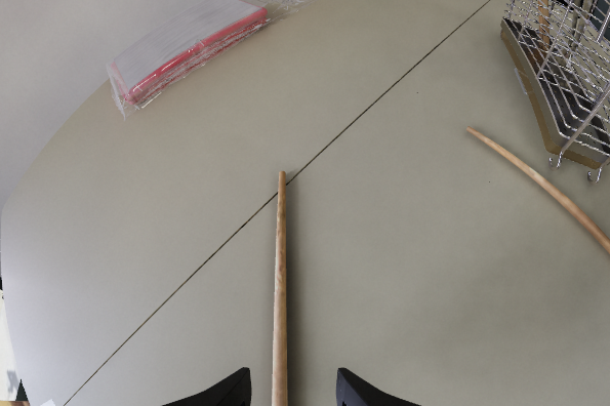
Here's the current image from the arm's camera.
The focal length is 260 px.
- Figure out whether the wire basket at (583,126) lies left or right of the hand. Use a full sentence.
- Relative to the gripper, the wire basket at (583,126) is on the right.
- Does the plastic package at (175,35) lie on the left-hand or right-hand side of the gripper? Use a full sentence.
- To reach the plastic package at (175,35), the hand has to go left.
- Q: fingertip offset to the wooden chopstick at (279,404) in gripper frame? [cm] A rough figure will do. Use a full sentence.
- My fingers reach the wooden chopstick at (279,404) once I move 1 cm left, 4 cm down and 2 cm forward.
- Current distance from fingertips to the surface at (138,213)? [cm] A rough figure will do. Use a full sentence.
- The gap from the gripper tips to the surface at (138,213) is around 18 cm.
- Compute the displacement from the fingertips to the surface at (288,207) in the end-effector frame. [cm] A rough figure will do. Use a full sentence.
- From the current fingertip position, the surface at (288,207) is reached by moving 0 cm left, 7 cm up and 8 cm forward.
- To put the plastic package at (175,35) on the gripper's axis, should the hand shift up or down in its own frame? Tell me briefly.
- Go up.
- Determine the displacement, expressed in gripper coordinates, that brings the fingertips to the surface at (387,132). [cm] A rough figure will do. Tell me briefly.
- You'd move 7 cm right, 12 cm up and 10 cm forward.
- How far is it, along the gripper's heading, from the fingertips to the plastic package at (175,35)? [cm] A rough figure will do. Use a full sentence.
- The gripper's remaining advance to be level with the plastic package at (175,35) is 20 cm.
